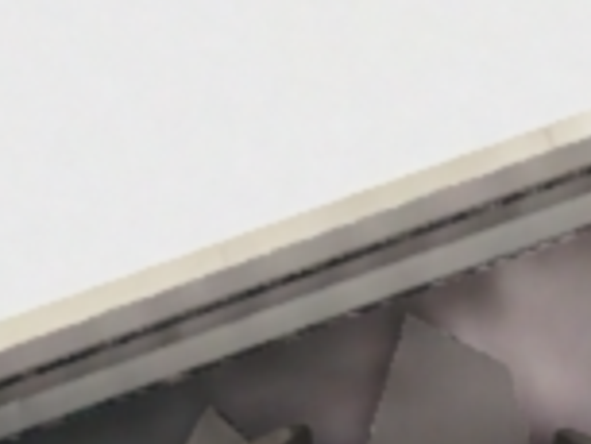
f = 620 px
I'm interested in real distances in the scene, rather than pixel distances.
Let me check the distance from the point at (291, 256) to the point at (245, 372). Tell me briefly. I'd say 0.038 meters.
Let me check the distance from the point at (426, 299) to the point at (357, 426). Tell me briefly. I'd say 0.038 meters.
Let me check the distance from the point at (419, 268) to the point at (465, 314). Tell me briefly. I'd say 0.025 meters.
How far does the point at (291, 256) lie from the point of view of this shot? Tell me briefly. Somewhere near 0.147 meters.
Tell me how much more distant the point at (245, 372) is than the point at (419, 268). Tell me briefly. Something like 0.026 meters.
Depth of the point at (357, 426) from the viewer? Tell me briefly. Close to 0.156 meters.
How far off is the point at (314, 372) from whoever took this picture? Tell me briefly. Maybe 0.161 meters.
